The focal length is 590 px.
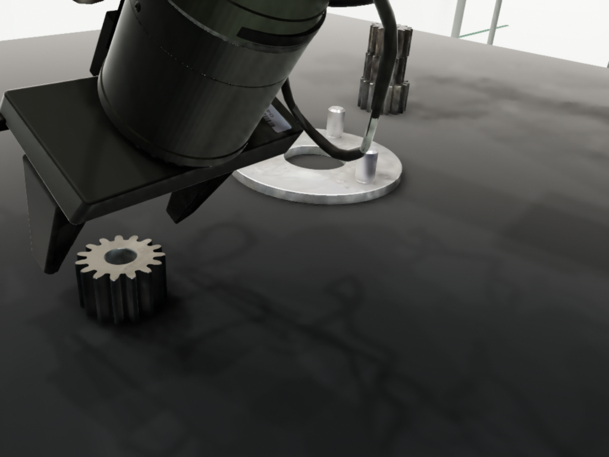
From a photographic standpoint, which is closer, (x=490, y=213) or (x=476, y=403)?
(x=476, y=403)

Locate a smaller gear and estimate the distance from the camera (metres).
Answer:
(140,267), 0.278 metres

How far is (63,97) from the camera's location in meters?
0.20

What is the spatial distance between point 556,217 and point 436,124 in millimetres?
199

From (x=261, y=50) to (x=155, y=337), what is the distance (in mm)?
156

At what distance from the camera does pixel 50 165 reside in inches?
7.40

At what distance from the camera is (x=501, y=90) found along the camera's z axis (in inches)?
28.62

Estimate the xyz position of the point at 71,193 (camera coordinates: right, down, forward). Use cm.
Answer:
(-7.3, -1.1, 18.6)

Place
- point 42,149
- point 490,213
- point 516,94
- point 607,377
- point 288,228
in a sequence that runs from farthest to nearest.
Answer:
point 516,94 → point 490,213 → point 288,228 → point 607,377 → point 42,149

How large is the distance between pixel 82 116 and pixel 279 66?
71 millimetres

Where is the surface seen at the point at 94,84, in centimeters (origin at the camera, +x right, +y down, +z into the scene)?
(-7.5, -5.1, 21.0)

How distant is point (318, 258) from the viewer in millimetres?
346

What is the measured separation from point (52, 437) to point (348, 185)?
0.854 ft

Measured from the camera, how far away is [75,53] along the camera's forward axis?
28.68 inches

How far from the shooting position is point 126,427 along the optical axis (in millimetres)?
227

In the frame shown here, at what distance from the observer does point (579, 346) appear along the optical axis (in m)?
0.29

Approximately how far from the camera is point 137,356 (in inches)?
10.31

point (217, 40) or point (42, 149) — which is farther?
point (42, 149)
